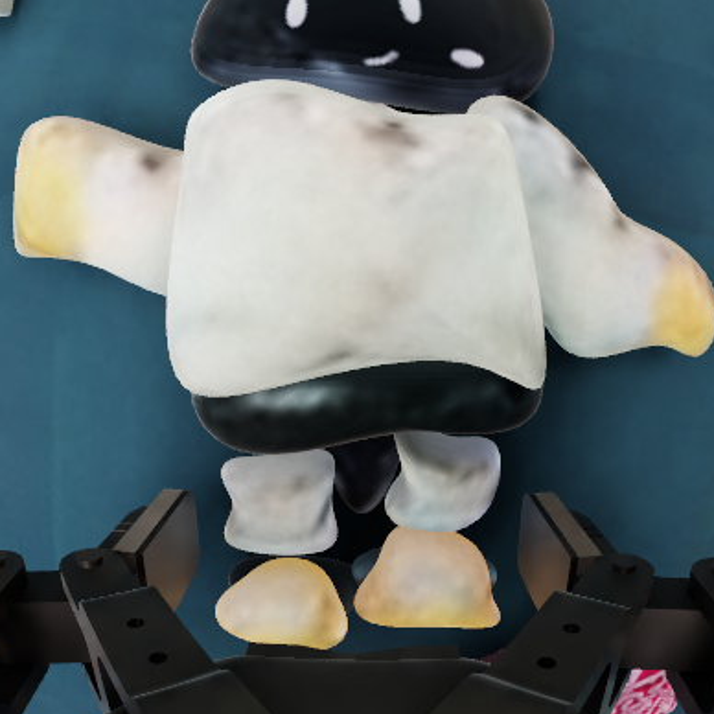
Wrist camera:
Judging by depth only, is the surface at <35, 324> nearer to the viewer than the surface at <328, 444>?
No.

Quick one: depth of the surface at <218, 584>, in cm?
18.1

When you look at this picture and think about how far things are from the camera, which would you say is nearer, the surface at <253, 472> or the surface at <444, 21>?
surface at <444, 21>

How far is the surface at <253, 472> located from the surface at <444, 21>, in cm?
11.3

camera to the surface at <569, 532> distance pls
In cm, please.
11.6

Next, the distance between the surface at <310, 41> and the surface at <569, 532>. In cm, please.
11.6

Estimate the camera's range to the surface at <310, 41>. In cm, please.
11.4

